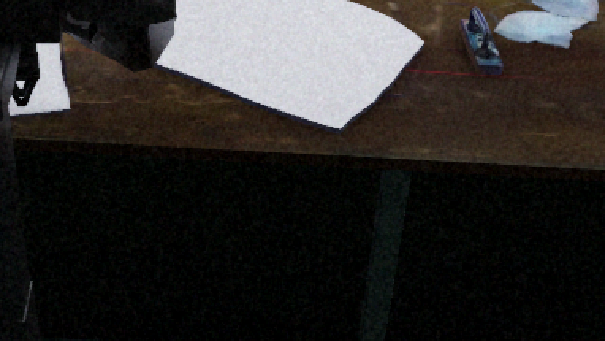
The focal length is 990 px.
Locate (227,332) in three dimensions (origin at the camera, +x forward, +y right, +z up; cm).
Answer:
(253.7, -19.4, -41.5)

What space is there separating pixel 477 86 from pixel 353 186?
117.7cm

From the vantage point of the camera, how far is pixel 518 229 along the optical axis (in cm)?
296.9

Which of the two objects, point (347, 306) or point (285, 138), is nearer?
point (285, 138)

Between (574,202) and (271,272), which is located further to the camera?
(574,202)

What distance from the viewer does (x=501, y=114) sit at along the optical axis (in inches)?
73.33

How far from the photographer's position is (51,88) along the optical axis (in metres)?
1.824

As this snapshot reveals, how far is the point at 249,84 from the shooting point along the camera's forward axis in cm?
187.2

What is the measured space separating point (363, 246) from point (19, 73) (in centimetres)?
140.6

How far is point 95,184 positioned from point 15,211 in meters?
1.864

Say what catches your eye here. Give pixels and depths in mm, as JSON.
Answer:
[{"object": "metal weight", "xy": [479, 42], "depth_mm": 2042}, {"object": "small white cloth offcut", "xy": [545, 27], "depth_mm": 2144}]

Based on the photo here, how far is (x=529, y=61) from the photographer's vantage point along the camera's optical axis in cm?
203.6

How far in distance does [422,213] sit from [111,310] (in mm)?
987

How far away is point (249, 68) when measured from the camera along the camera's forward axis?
192.0cm

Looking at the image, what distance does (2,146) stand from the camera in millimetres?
1081

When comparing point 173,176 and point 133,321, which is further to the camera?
point 173,176

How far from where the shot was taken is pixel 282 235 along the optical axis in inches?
112.93

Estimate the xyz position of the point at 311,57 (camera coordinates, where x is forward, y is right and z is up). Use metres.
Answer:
(1.970, 0.017, 0.223)
